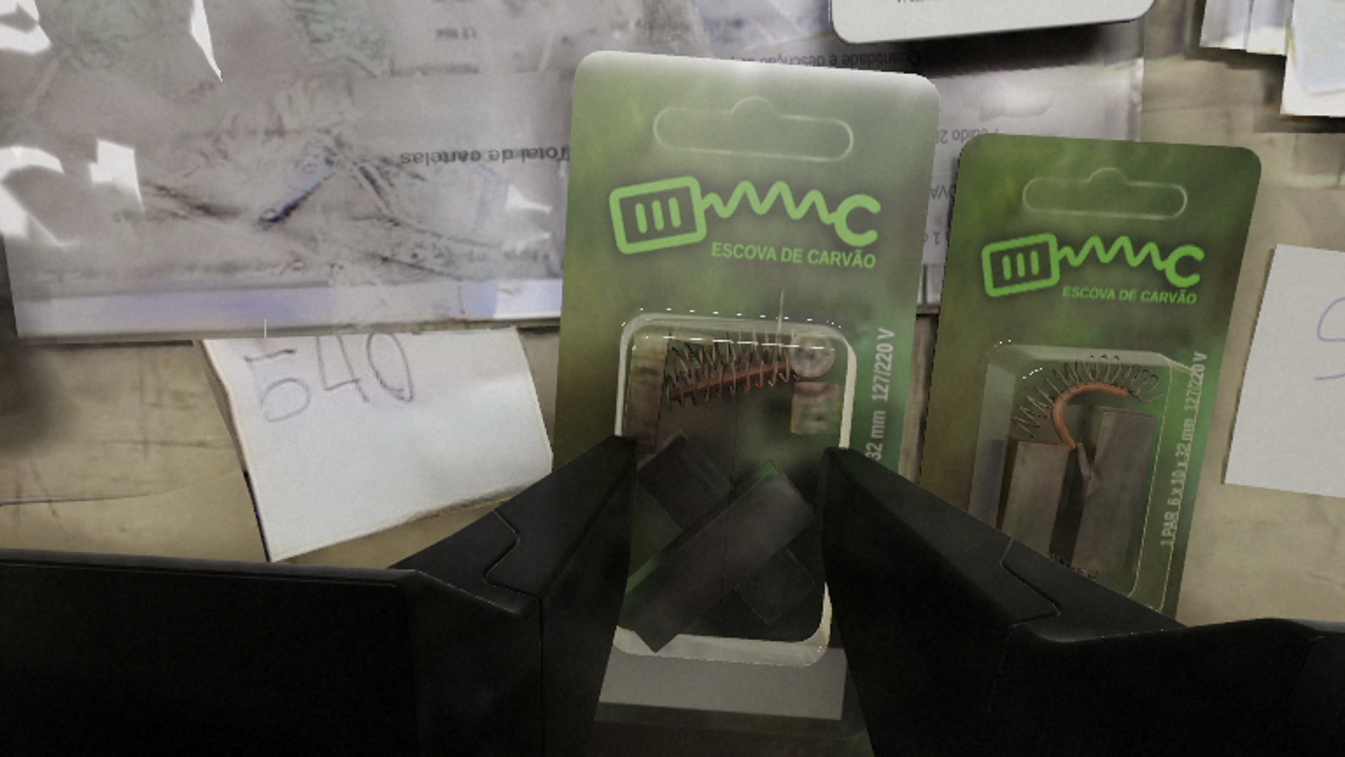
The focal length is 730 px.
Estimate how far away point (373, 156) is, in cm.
13.8
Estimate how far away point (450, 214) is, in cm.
13.9
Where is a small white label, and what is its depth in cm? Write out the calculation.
Pixel: (435, 438)
Edges: (287, 447), (533, 382)
Size in the image = √((533 − 287)² + (447 − 382)²) = 254 px
Real size ≈ 5.2 cm
Depth = focal length × real size / size in the image = 730 × 5.2 / 254 = 14.9 cm
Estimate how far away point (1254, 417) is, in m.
0.145
